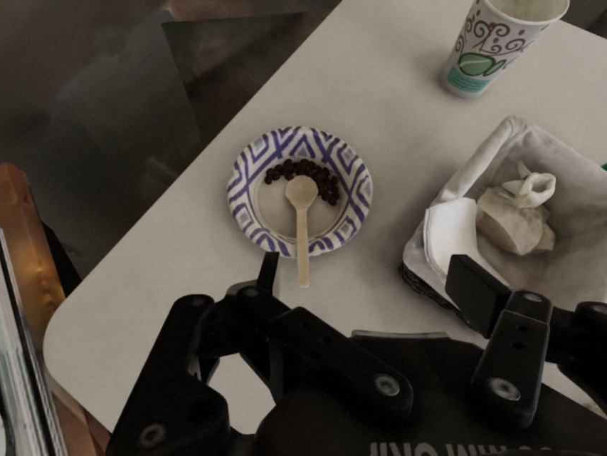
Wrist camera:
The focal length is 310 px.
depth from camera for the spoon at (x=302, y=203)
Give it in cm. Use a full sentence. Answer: The spoon at (x=302, y=203) lies at roughly 34.0 cm from the camera.
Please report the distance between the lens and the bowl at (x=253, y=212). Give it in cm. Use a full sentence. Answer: The camera is separated from the bowl at (x=253, y=212) by 32.9 cm.
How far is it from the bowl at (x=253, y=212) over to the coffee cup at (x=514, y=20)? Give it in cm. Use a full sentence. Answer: The coffee cup at (x=514, y=20) lies at a distance from the bowl at (x=253, y=212) of about 31.8 cm.
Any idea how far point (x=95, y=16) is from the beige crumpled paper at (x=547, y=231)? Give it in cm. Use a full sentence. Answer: The direct distance between point (x=95, y=16) and the beige crumpled paper at (x=547, y=231) works out to 198.0 cm.
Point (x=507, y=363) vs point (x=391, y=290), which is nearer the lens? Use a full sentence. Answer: When point (x=507, y=363) and point (x=391, y=290) are compared by distance to the camera, the closer is point (x=507, y=363).
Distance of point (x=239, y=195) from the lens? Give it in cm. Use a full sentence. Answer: The z-distance from the camera to point (x=239, y=195) is 31.3 cm.
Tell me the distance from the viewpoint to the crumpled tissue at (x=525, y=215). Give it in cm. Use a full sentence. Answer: Seen from the camera, the crumpled tissue at (x=525, y=215) lies at a depth of 31.7 cm.
